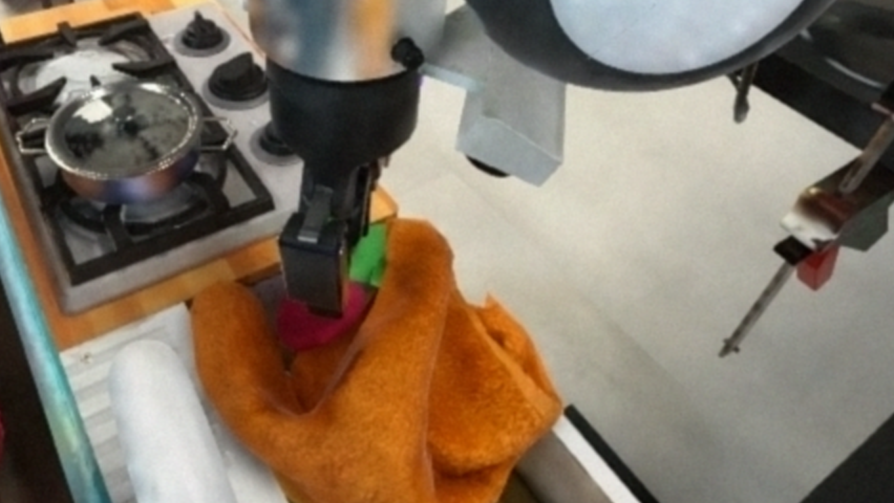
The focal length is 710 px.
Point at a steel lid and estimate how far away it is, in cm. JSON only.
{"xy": [119, 127], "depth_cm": 46.2}
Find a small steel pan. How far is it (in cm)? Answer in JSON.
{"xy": [148, 188], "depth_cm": 44.7}
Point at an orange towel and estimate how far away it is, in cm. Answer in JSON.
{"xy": [381, 415], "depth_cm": 34.3}
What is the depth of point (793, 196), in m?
1.365
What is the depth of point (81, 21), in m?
0.683
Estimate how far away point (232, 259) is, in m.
0.474
